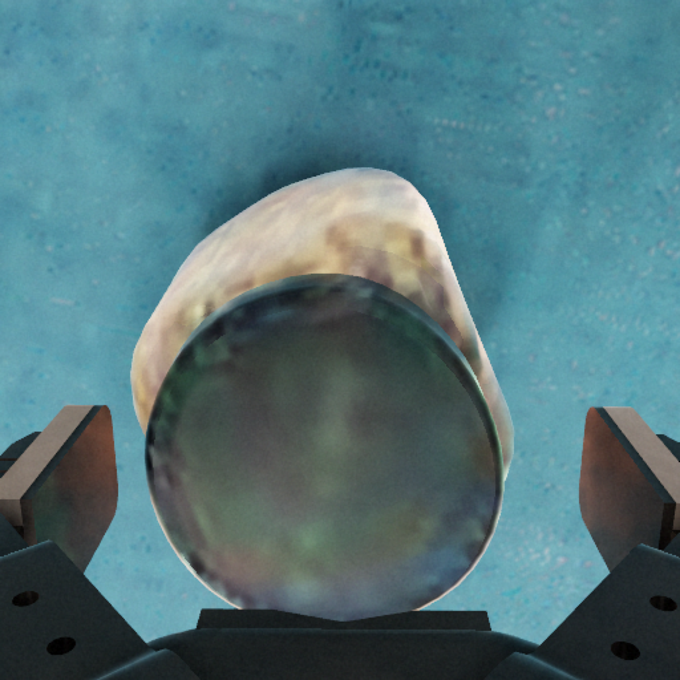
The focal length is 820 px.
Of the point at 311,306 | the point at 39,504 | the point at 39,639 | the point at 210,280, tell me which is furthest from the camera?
the point at 210,280

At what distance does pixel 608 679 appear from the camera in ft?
0.225

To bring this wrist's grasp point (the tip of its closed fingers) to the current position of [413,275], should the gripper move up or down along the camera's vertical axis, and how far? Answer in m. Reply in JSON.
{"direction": "up", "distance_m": 0.031}

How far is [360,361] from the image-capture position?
0.140 meters

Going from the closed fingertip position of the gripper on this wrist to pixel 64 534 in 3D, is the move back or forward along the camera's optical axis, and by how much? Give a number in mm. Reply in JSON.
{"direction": "back", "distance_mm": 31}

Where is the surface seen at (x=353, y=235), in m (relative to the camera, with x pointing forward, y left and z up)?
(0.157, -0.003, 0.020)

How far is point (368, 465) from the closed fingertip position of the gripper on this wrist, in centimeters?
0.9

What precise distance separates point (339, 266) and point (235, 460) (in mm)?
40

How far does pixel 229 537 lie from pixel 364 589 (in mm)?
27

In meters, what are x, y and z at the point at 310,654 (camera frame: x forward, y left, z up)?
(0.081, 0.003, -0.031)

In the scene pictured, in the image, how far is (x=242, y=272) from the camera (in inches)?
6.36

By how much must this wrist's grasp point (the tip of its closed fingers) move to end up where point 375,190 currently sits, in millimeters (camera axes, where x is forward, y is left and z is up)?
(31, -7, 53)

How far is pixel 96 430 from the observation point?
13.8cm

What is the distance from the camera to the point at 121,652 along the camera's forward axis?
0.236 feet

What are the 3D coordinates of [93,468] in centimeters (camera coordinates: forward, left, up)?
(13.7, 4.1, -2.1)

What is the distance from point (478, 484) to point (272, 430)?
0.125ft

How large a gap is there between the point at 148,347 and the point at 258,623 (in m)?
0.087

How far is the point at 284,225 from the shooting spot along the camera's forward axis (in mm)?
181

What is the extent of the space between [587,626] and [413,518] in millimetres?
74

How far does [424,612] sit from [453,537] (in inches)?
2.47

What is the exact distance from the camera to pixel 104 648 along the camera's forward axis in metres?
0.072

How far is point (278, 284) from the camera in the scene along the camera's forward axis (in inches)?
5.78

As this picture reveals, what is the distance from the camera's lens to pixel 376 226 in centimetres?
16.0

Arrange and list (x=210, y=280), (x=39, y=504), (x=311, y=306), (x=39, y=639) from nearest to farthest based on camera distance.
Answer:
(x=39, y=639) < (x=39, y=504) < (x=311, y=306) < (x=210, y=280)

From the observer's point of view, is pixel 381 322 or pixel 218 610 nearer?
pixel 218 610

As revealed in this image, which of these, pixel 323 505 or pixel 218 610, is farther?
pixel 323 505
